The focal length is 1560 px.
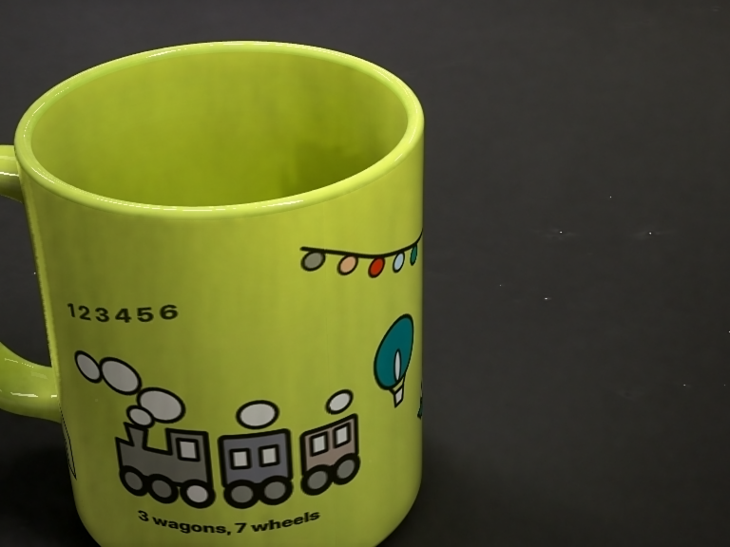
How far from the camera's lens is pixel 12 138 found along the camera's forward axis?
54.4cm

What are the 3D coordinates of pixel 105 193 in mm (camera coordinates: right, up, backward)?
(-61, 19, -364)

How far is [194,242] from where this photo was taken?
0.294 m

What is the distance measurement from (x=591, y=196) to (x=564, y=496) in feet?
0.500

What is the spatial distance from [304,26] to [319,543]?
0.329 metres

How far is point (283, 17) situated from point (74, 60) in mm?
89

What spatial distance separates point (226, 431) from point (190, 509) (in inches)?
0.90

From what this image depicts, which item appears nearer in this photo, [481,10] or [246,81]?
[246,81]

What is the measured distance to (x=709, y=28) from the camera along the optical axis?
0.614 m

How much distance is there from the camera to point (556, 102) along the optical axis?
1.832ft

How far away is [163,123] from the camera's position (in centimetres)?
36.8

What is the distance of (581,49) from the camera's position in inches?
23.59

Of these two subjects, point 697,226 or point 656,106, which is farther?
point 656,106

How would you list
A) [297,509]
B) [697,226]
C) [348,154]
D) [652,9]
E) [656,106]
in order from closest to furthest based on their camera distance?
[297,509], [348,154], [697,226], [656,106], [652,9]

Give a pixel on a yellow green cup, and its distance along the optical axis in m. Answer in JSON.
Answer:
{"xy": [182, 220], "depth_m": 0.292}

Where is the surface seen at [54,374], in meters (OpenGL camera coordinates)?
(-0.068, -0.022, -0.343)

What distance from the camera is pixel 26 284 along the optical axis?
1.502ft

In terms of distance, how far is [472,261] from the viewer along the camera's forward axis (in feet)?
1.518
